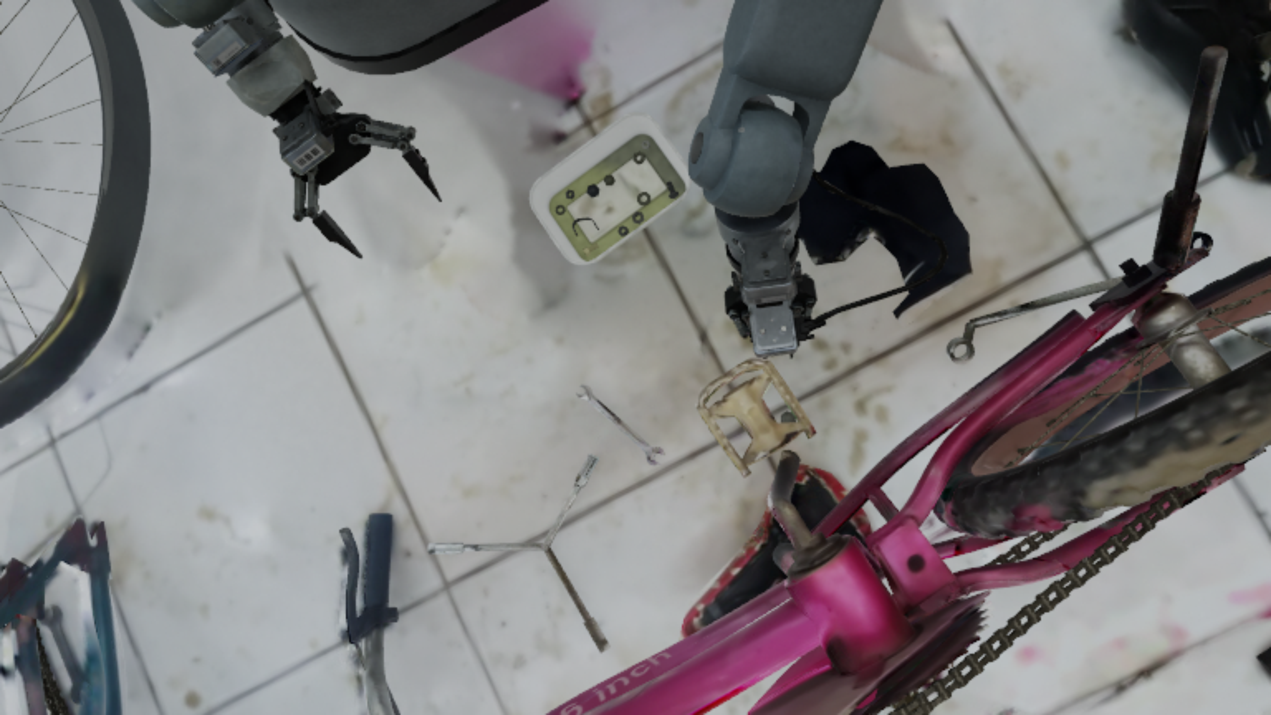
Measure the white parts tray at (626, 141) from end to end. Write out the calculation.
Physical size ≈ 18.7 cm
Opposite edges: (547, 234), (672, 144)
Size in pixels = sqrt((672 - 547)^2 + (234 - 144)^2) = 154 px
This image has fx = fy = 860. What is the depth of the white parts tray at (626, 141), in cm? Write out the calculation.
Distance = focal length * physical size / size in pixels = 860 * 18.7 / 154 = 104.4 cm
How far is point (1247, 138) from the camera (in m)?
0.950
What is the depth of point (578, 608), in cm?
105.0
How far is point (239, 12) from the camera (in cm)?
75.6
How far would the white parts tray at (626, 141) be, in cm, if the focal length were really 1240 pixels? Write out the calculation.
Distance = focal length * physical size / size in pixels = 1240 * 18.7 / 154 = 150.6 cm
